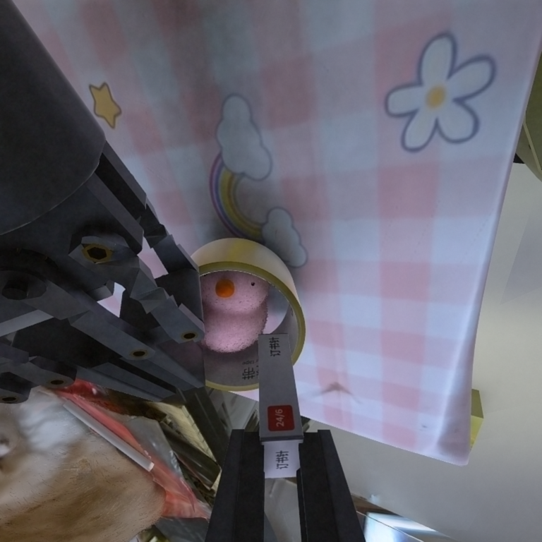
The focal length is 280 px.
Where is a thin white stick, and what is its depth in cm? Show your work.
Location: (130, 453)
Edge pixels: (65, 402), (151, 467)
Span in the image = √((151 − 65)² + (467 − 402)²) = 108 px
Real span ≈ 16.0 cm
Distance = focal length × real span ÷ span in the image = 280 × 16.0 ÷ 108 = 41.5 cm
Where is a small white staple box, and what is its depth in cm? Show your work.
Location: (281, 404)
Edge pixels: (259, 406), (298, 405)
Span in the image = √((298 − 259)² + (406 − 405)²) = 39 px
Real span ≈ 1.5 cm
Distance = focal length × real span ÷ span in the image = 280 × 1.5 ÷ 39 = 10.8 cm
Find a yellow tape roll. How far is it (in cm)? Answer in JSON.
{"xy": [257, 262], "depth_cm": 14.9}
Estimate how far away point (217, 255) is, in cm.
15.0
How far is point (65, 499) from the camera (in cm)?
41.0
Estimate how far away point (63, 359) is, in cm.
10.2
